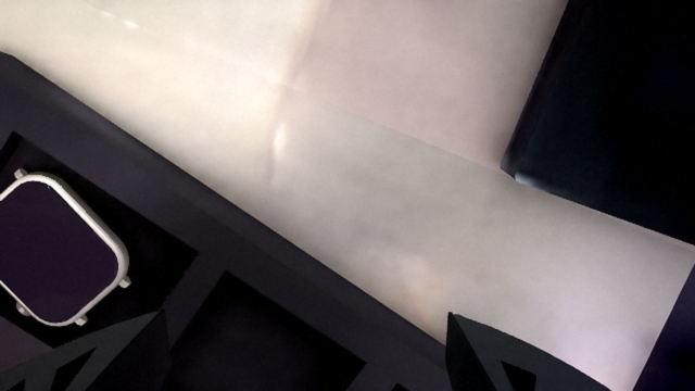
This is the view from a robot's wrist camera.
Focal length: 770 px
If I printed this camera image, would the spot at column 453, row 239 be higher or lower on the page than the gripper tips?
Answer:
In the camera image, the spot at column 453, row 239 appears higher than the gripper tips.
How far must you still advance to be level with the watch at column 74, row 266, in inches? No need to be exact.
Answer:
Around 4 in to go.
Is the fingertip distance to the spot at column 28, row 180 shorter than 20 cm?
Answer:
Yes.
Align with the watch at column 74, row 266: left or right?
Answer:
I'd say left.
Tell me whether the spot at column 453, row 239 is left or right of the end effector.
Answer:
I'd say right.
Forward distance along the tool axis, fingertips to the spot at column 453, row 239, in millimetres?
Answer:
Approximately 124 mm.
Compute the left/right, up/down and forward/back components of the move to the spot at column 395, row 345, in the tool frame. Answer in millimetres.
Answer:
The gripper should go 23 mm to the right, 60 mm down and 90 mm forward.
